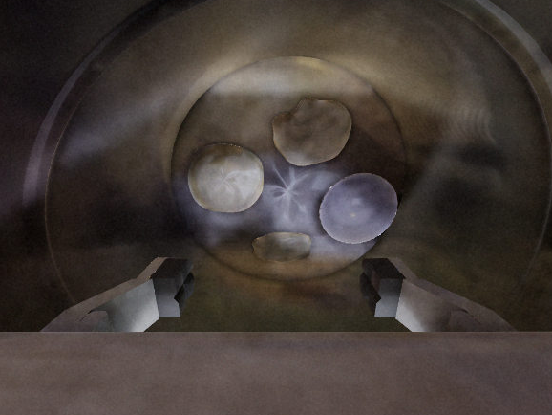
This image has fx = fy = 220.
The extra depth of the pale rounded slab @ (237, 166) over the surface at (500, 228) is 15.6 centimeters.
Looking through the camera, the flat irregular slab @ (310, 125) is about 38.8 centimeters away.
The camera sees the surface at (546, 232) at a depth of 21.2 centimeters.
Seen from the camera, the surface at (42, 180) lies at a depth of 16.8 centimeters.
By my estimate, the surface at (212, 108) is 39.0 centimeters from the camera.
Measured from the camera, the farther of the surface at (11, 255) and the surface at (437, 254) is the surface at (437, 254).
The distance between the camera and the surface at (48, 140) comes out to 15.4 centimeters.
